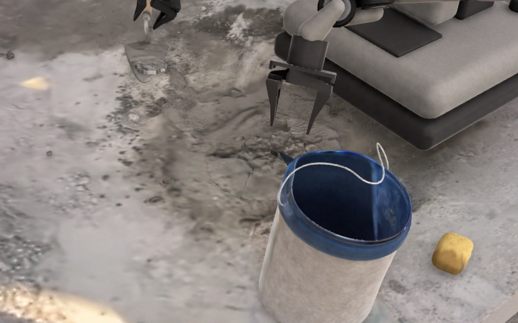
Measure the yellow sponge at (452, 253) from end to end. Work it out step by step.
Physical size ≈ 6.1 cm
Opposite edges: (436, 246), (467, 260)
Size in the image = sqrt((467 - 436)^2 + (260 - 246)^2) = 34 px
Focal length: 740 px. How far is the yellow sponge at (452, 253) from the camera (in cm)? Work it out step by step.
Distance from the camera = focal length * physical size / size in the image = 740 * 6.1 / 34 = 132.8 cm
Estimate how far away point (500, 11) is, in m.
1.719
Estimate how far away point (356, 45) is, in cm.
158.4
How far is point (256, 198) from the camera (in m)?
1.477
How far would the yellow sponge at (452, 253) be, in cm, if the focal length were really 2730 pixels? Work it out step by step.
Distance from the camera = focal length * physical size / size in the image = 2730 * 6.1 / 34 = 489.8 cm
